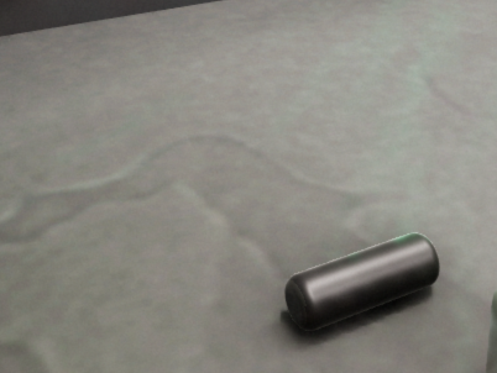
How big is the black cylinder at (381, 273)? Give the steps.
Physical size: about 2.5 cm
Endpoints: (288, 308), (437, 253)
Size in pixels = sqrt((437 - 288)^2 + (308 - 253)^2) = 159 px
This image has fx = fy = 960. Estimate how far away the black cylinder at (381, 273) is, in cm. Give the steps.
Depth = focal length * physical size / size in pixels = 960 * 2.5 / 159 = 15.1 cm
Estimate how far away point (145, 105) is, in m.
0.209
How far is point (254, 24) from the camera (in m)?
0.246
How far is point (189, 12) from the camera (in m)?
0.252
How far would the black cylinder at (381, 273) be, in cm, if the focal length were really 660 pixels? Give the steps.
Depth = focal length * physical size / size in pixels = 660 * 2.5 / 159 = 10.4 cm
